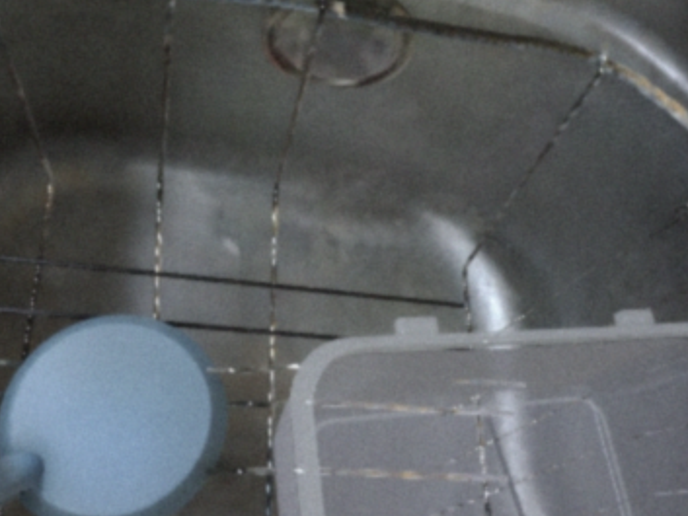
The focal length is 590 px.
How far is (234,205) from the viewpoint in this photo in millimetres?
371

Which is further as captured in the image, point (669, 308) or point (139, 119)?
point (139, 119)

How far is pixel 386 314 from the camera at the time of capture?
1.245 ft

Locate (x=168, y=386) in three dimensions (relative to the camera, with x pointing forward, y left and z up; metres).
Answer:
(0.218, 0.066, -0.049)

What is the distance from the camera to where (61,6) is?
0.25 metres

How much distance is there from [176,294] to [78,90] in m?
0.12

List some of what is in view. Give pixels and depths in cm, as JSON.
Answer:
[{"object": "blue handled disc", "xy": [96, 431], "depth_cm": 20.5}]

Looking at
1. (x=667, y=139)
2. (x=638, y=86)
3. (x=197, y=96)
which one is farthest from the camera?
(x=197, y=96)

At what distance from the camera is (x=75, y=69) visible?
11.27 inches

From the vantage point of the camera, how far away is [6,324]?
1.005 ft

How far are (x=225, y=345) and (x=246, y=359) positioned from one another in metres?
0.01

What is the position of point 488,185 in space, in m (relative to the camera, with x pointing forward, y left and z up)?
(0.371, -0.089, 0.045)

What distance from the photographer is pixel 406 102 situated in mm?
315

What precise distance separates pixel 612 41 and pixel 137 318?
0.23m

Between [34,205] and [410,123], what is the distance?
220 mm

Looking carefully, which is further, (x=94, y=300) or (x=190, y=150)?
(x=190, y=150)

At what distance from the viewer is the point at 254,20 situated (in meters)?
0.26

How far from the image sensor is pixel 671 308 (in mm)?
276
